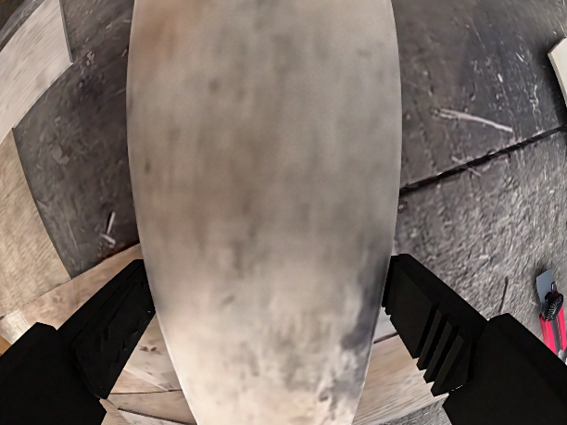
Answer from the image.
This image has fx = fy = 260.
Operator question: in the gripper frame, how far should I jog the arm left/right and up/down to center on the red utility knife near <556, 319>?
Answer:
The alignment correction needed for the red utility knife near <556, 319> in the gripper frame is 0.247 meters right and 0.075 meters down.
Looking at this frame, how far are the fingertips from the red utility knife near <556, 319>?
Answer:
The red utility knife near <556, 319> is 0.260 meters away.
